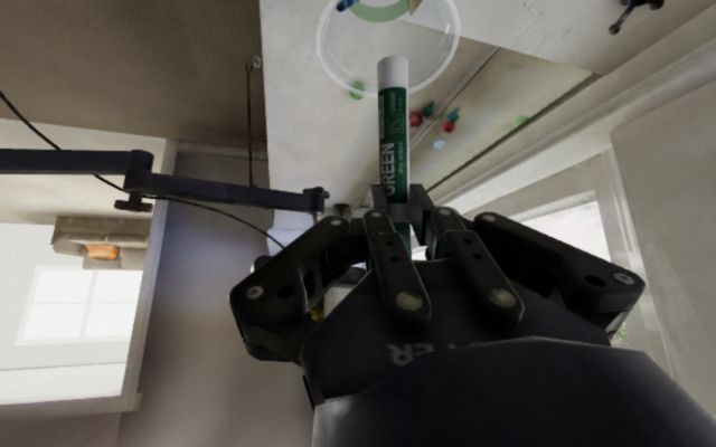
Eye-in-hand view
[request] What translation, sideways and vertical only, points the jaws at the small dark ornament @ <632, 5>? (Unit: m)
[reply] Right by 0.234 m; up by 0.121 m.
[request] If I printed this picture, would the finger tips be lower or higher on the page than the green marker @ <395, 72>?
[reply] Lower.
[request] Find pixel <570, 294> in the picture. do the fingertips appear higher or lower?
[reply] Higher.
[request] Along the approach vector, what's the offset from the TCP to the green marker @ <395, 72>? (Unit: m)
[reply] 0.015 m.
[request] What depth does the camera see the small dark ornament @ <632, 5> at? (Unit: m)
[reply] 0.253 m.
